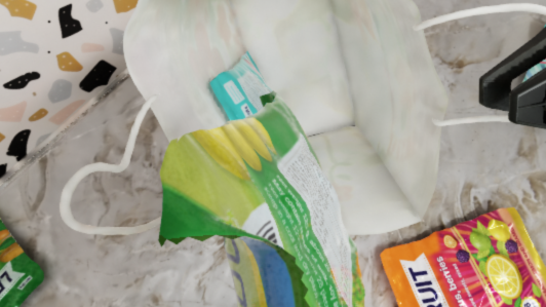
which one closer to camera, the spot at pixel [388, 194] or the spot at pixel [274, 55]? Of the two, the spot at pixel [388, 194] and the spot at pixel [274, 55], the one nearest the camera is the spot at pixel [388, 194].
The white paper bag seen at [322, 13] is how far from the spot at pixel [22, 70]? Between the spot at pixel [22, 70] and the white paper bag seen at [322, 13], the distance is 40.6 centimeters.
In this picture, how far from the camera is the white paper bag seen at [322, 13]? The depth of the white paper bag seen at [322, 13] is 47.4 centimeters.
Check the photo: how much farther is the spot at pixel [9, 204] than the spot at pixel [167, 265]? The camera's distance to the spot at pixel [9, 204] is greater than its distance to the spot at pixel [167, 265] by 8.8 centimeters.
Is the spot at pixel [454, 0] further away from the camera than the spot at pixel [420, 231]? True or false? True.
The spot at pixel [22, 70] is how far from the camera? The spot at pixel [22, 70] is at a depth of 56.7 centimeters.
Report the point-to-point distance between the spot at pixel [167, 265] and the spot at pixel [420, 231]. The spot at pixel [167, 265] and the spot at pixel [420, 231] are 31.4 centimeters apart.
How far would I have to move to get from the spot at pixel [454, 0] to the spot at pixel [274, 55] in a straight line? The spot at pixel [454, 0] and the spot at pixel [274, 55] are 29.3 centimeters apart.
